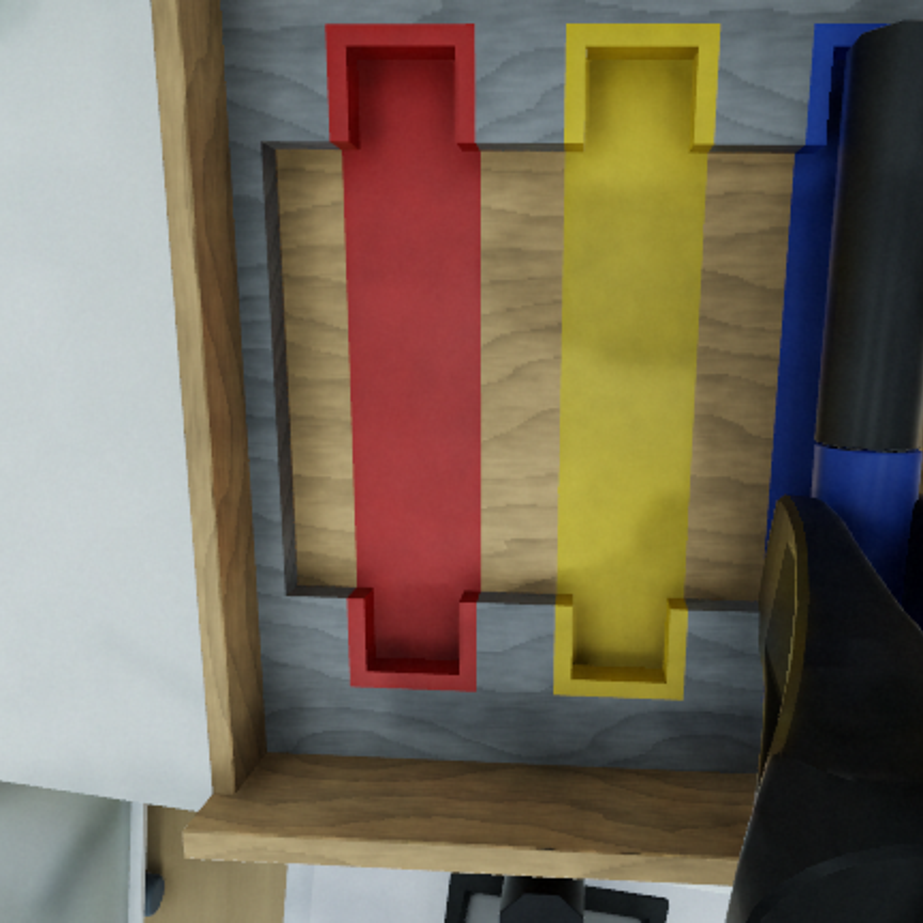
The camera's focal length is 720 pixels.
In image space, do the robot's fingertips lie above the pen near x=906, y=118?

no

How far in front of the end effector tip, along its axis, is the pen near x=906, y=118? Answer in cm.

1.3 centimeters

